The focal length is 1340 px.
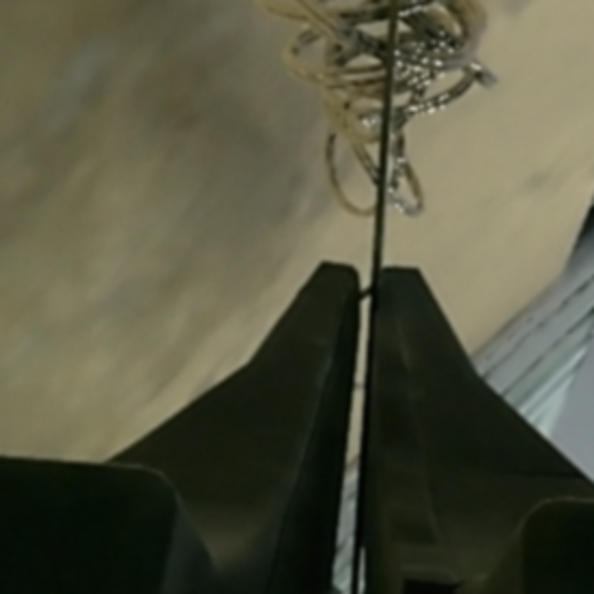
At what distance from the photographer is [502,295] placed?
44.4cm

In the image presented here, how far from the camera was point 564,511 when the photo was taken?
0.132ft

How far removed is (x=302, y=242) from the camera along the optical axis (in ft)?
0.957

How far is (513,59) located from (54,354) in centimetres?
14.6

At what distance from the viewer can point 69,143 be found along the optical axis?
20.3 cm

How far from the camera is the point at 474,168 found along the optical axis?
13.77 inches

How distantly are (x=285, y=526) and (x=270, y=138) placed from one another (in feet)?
0.563

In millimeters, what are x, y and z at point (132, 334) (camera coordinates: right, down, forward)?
(-31, 7, 256)

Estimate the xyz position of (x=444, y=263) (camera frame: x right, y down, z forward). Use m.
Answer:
(0.042, -0.009, 0.376)

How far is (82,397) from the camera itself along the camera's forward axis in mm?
255

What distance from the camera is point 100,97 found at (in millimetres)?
202

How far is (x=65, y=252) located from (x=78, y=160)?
0.019m

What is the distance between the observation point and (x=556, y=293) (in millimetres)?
483

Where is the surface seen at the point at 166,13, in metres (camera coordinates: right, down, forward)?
(-0.020, -0.043, 0.202)

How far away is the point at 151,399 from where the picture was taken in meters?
0.279
